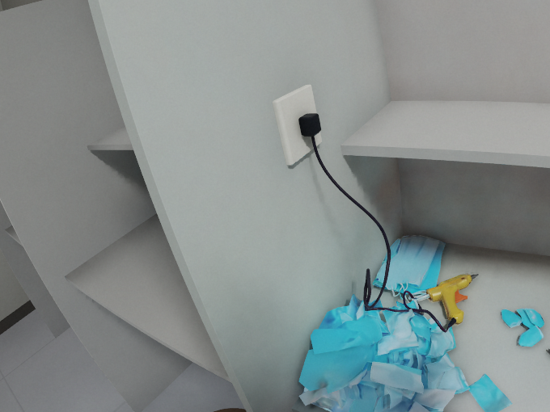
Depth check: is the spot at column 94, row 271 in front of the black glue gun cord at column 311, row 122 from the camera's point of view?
No
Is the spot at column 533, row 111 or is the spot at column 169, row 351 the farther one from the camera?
It's the spot at column 169, row 351.
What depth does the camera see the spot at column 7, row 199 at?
Close to 93.1cm.
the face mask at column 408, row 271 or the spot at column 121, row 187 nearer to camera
Going with the face mask at column 408, row 271.
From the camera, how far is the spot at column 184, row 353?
It's about 73.8cm away.
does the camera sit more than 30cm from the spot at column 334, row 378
Yes
